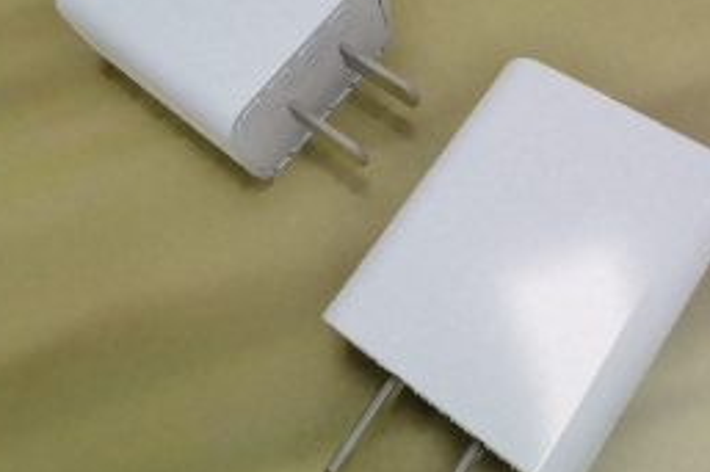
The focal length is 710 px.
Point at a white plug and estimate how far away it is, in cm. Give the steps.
Location: (520, 293)
Edges: (381, 234), (637, 385)
Size in pixels = sqrt((637 - 381)^2 + (385 - 234)^2) = 297 px
True size ≈ 3.5 cm
Depth = focal length * true size / size in pixels = 710 * 3.5 / 297 = 8.4 cm
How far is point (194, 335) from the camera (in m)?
0.12
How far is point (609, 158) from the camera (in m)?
0.09
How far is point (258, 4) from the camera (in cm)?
11.2
